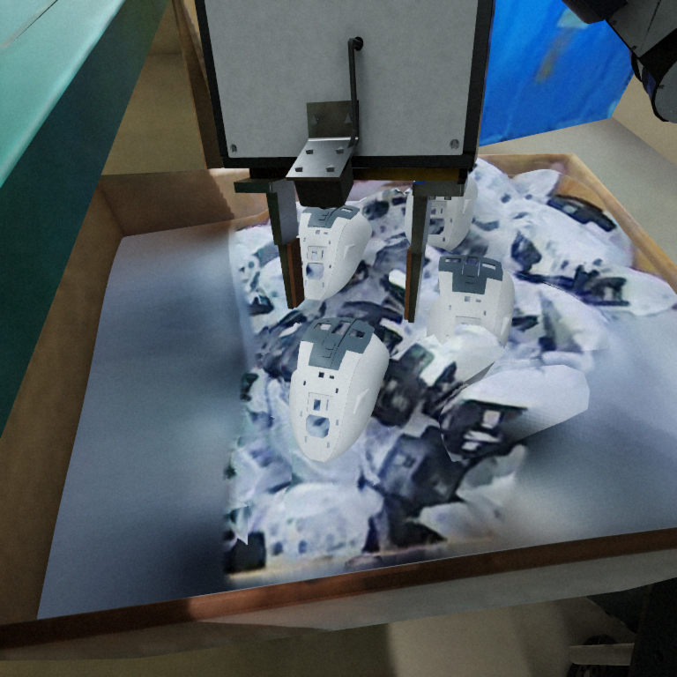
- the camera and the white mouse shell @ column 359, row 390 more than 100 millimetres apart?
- yes
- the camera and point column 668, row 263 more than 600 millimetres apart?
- no
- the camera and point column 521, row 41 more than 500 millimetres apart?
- yes
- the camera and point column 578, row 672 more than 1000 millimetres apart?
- no
